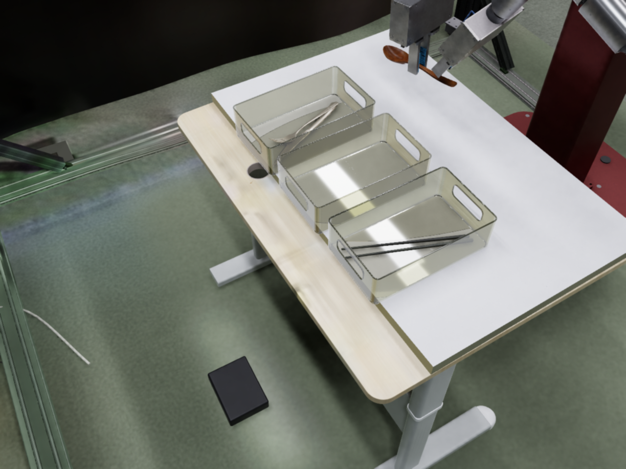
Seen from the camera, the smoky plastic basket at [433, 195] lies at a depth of one hundred twenty-one centimetres.
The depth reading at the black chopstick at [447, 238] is one hundred fourteen centimetres.
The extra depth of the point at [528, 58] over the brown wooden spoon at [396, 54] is one hundred twenty-two centimetres.
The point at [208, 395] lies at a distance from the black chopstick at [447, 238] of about eighty-two centimetres.
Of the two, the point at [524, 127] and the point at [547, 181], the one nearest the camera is the point at [547, 181].
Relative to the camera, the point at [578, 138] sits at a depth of one hundred forty-six centimetres.
